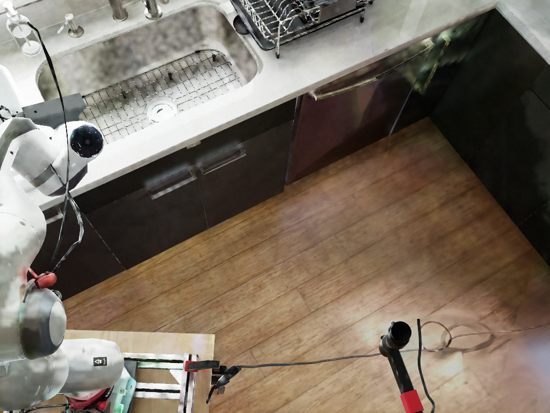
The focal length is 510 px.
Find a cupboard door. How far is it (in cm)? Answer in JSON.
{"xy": [230, 191], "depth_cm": 209.3}
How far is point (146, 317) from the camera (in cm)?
224.2
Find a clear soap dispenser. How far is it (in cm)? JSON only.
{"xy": [26, 36], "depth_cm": 159.6}
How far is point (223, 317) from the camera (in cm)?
225.9
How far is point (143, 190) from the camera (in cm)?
172.4
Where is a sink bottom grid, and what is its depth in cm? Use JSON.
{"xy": [214, 59], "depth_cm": 199.3}
